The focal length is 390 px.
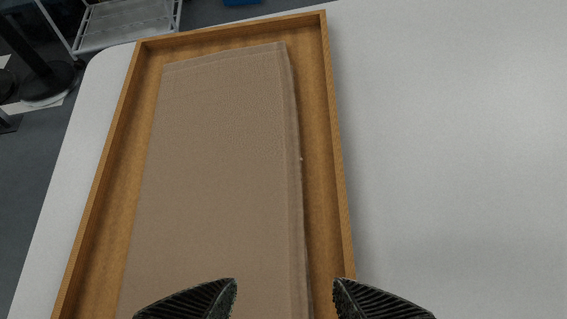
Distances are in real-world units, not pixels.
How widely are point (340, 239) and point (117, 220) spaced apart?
8.88 inches

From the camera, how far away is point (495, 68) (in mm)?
435

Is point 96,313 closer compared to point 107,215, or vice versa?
point 96,313

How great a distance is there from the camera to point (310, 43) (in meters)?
0.500

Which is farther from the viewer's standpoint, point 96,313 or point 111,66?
point 111,66

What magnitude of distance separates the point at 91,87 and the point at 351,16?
36.7 cm

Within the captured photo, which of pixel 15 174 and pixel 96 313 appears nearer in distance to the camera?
pixel 96 313

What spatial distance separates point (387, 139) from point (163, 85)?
0.283 metres

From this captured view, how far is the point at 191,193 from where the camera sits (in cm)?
39.0

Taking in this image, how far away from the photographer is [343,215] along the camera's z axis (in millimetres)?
340

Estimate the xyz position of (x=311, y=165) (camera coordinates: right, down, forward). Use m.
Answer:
(0.028, 0.006, 0.396)

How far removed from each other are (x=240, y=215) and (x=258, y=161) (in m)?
0.062

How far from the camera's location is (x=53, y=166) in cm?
159.8

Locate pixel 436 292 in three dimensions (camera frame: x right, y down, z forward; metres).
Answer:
(0.123, 0.106, 0.316)

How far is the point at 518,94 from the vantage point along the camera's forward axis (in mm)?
409

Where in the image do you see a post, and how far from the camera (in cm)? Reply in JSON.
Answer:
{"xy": [52, 94], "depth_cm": 182.9}

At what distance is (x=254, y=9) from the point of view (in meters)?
1.974

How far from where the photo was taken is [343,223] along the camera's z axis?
1.104 ft

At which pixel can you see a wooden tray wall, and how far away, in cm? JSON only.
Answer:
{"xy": [334, 115], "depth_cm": 40.5}
